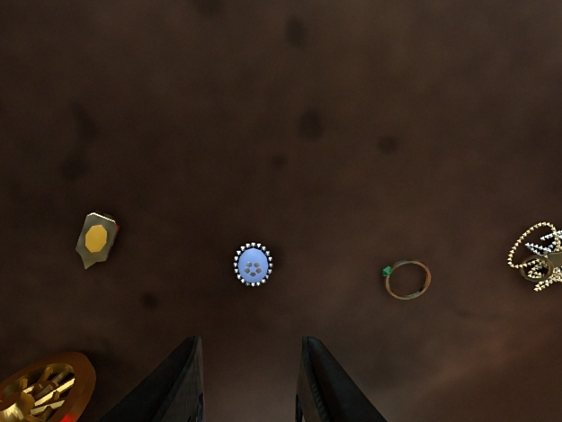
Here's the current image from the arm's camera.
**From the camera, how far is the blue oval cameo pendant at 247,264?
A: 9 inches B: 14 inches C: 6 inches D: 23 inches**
C

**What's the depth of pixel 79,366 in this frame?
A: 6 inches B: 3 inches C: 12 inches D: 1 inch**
A

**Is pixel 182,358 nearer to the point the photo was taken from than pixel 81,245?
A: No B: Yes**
B

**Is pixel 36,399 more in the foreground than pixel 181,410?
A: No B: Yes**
A

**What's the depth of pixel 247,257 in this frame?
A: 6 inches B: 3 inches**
A

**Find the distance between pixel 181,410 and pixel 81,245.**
4 inches.

